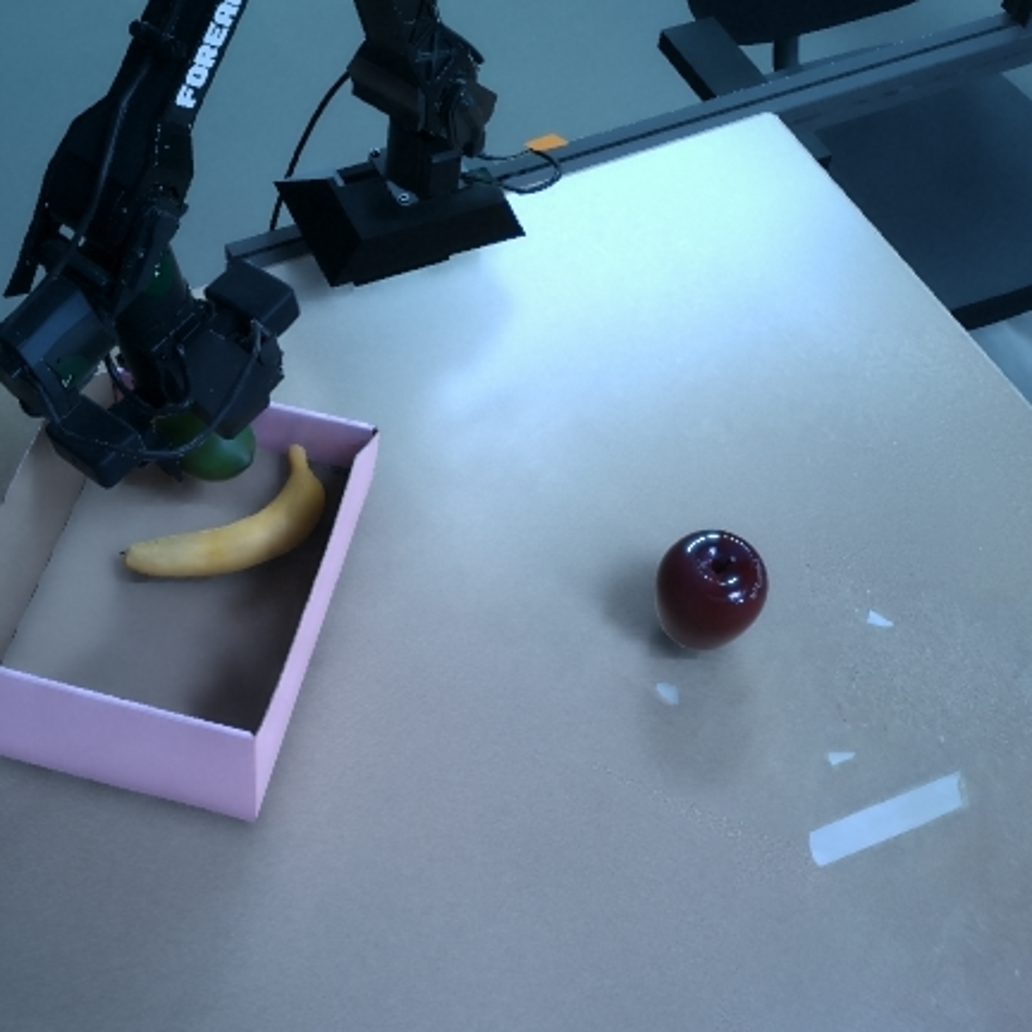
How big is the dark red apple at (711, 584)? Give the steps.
Real size: about 8.1 cm
Edges: (711, 530), (711, 649)
Size in pixels = 649 - 530 = 119 px
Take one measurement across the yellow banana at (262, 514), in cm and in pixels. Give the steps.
Real size: about 13.2 cm
Edges: (165, 575), (318, 480)
Size in pixels = sqrt((318 - 165)^2 + (575 - 480)^2) = 180 px
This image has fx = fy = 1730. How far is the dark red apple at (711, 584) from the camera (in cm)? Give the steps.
Distance = focal length * real size / size in pixels = 1730 * 8.1 / 119 = 117.8 cm
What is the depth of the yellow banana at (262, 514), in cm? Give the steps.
Distance = focal length * real size / size in pixels = 1730 * 13.2 / 180 = 126.9 cm
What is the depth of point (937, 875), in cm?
110.9
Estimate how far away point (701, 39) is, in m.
2.02
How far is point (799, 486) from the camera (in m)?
1.30
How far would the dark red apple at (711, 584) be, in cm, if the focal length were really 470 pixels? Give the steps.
Distance = focal length * real size / size in pixels = 470 * 8.1 / 119 = 32.0 cm
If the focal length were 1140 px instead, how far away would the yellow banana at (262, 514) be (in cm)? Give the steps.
Distance = focal length * real size / size in pixels = 1140 * 13.2 / 180 = 83.6 cm
